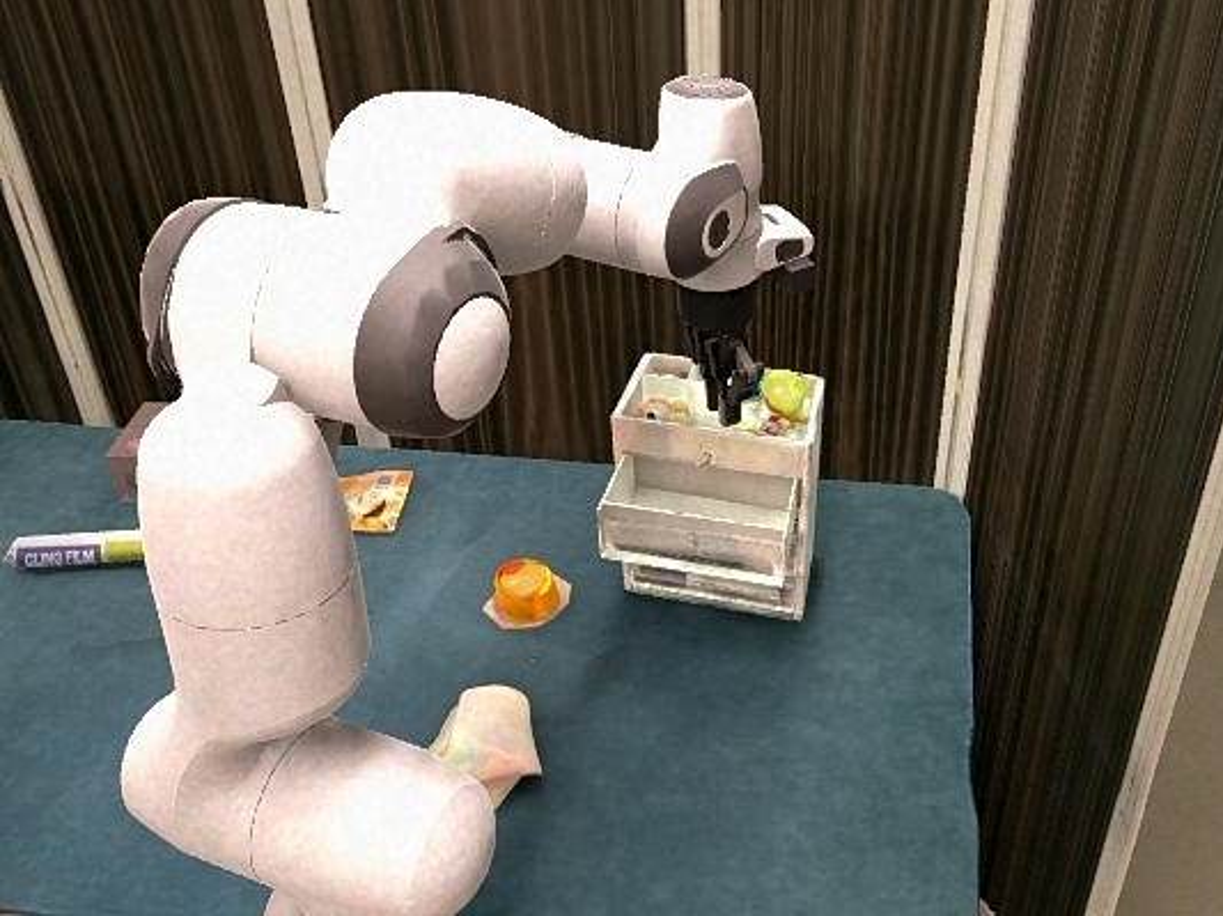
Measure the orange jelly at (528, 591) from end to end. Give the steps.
Real span ~ 8.3 cm
Edge pixels: (498, 623), (550, 570)
Span in pixels = sqrt((550 - 498)**2 + (623 - 570)**2) = 74 px
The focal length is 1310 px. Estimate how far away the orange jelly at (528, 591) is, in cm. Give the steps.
Distance from the camera = focal length * real span / span in pixels = 1310 * 8.3 / 74 = 146.9 cm
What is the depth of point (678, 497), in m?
1.425
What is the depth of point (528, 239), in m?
0.809
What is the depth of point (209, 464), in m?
0.656
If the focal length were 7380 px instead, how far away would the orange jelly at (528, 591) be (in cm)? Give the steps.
Distance from the camera = focal length * real span / span in pixels = 7380 * 8.3 / 74 = 827.8 cm
